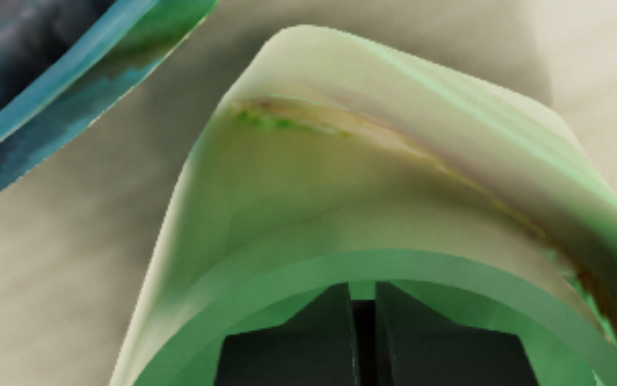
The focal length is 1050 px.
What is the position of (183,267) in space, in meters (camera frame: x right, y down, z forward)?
(-0.012, 0.007, 0.098)

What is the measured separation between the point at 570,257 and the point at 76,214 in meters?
0.118

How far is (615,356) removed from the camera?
0.271 feet

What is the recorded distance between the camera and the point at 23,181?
0.628 ft

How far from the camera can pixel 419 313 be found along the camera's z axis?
0.110 m

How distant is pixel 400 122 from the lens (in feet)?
0.363

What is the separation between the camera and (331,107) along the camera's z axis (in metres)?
0.105

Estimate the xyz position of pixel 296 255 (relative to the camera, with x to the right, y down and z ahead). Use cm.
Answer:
(-0.1, 0.5, 8.4)

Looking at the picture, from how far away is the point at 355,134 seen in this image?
0.332 feet

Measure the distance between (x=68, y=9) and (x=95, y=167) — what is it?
60 mm

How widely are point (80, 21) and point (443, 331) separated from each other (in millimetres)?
64

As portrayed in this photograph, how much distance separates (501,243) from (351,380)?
1.7 cm

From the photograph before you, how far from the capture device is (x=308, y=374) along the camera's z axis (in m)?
0.091

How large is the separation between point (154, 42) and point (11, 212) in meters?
0.085

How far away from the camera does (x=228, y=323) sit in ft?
0.277

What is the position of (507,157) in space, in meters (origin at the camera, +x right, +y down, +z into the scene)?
(0.021, -0.004, 0.112)

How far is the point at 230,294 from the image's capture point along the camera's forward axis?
3.29 inches
